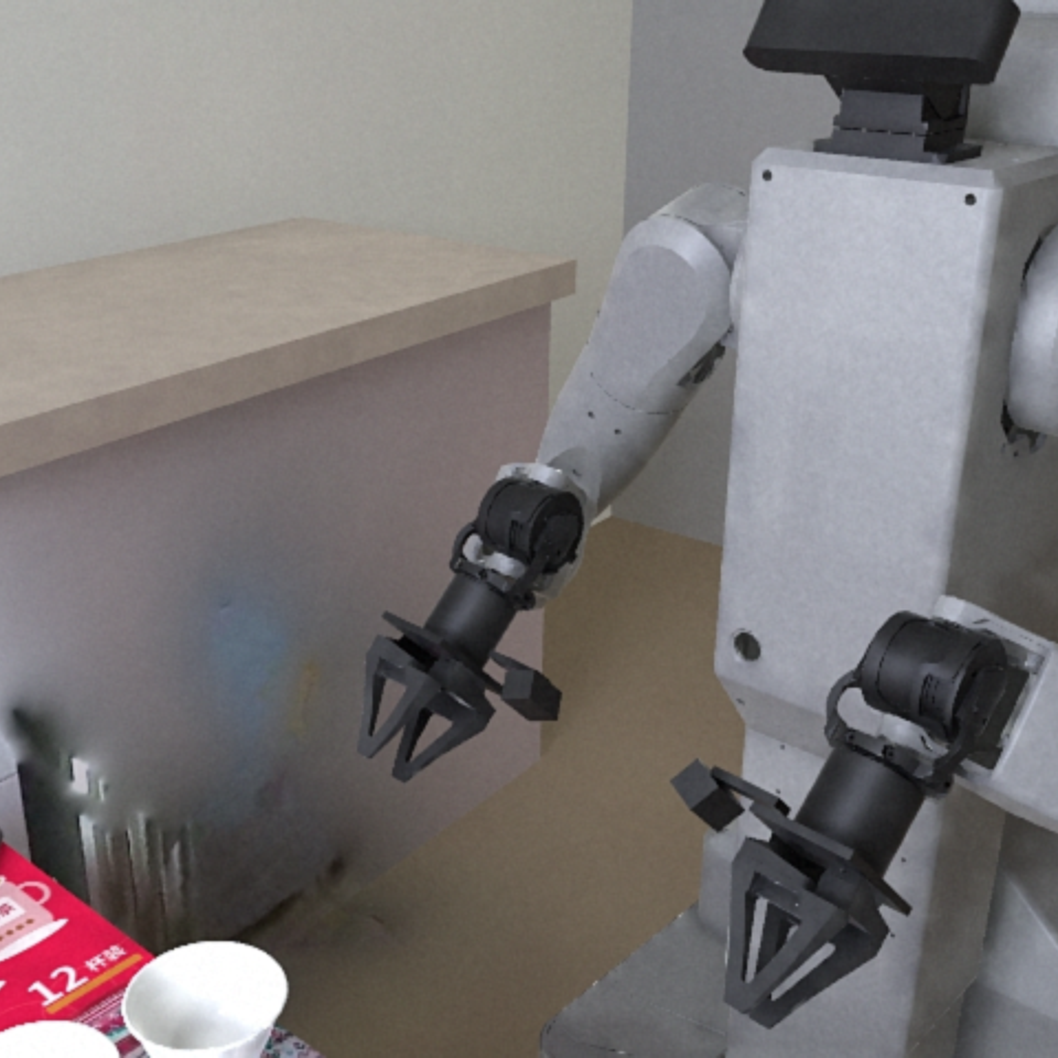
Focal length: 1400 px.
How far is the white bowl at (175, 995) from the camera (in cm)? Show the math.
True span ≈ 11.0 cm
Edge pixels: (123, 999), (286, 999)
Apparent span = 286 - 123 = 163 px
Depth = focal length * true span / apparent span = 1400 * 11.0 / 163 = 94.5 cm
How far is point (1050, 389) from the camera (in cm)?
96.5
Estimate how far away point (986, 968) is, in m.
1.331
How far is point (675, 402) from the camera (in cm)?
128.6
